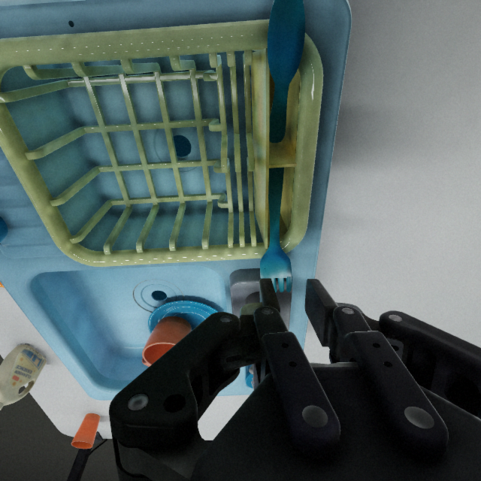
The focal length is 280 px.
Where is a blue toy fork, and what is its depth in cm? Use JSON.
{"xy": [277, 262], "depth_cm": 20.2}
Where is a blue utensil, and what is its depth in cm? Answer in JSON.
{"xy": [284, 32], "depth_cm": 12.3}
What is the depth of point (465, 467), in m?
0.06
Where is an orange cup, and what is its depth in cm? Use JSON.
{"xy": [85, 434], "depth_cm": 56.0}
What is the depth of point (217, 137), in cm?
22.1
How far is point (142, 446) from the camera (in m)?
0.07
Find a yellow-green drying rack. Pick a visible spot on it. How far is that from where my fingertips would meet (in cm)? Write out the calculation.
Where the fingertips would meet: at (287, 292), depth ~ 16.9 cm
Yellow-green drying rack: at (119, 45), depth ~ 13.0 cm
Forward = object depth - fingertip depth = 13.0 - 16.9 = -3.9 cm
Right of the fingertips ~ -8.5 cm
Down from the fingertips ~ -12.3 cm
Straight-line distance = sqrt(forward**2 + right**2 + down**2) = sqrt((-3.9)**2 + (-8.5)**2 + (-12.3)**2) = 15.5 cm
